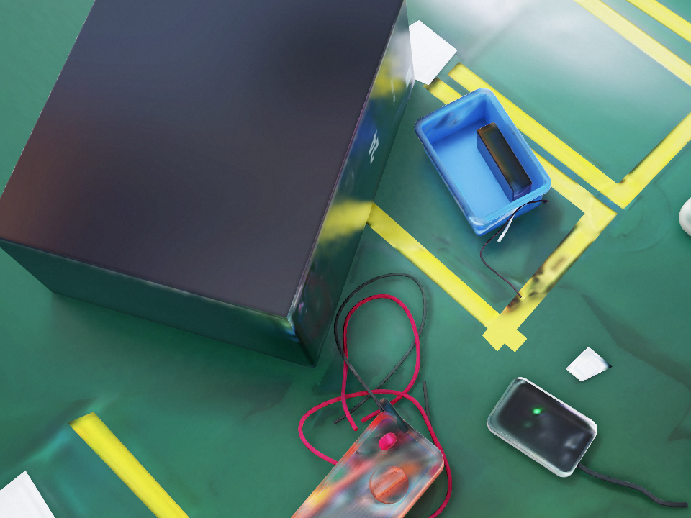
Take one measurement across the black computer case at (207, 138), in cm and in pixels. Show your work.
Actual size: about 36.1 cm
Endpoints: (53, 85), (374, 196)
Apparent size = sqrt((374 - 53)^2 + (196 - 85)^2) = 340 px
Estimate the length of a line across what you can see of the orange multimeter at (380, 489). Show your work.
Actual size: about 8.5 cm
Endpoints: (340, 459), (408, 510)
Apparent size = sqrt((408 - 340)^2 + (510 - 459)^2) = 85 px
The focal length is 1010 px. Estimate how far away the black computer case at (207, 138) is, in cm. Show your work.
Depth = focal length * actual size / apparent size = 1010 * 36.1 / 340 = 107.2 cm
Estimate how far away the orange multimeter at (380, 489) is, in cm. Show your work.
Depth = focal length * actual size / apparent size = 1010 * 8.5 / 85 = 101.0 cm
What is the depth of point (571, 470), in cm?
102.1
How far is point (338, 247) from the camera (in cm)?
106.4
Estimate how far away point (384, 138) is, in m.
1.139
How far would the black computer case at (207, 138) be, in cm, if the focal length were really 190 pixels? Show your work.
Depth = focal length * actual size / apparent size = 190 * 36.1 / 340 = 20.2 cm
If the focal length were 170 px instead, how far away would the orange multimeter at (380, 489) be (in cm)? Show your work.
Depth = focal length * actual size / apparent size = 170 * 8.5 / 85 = 17.0 cm
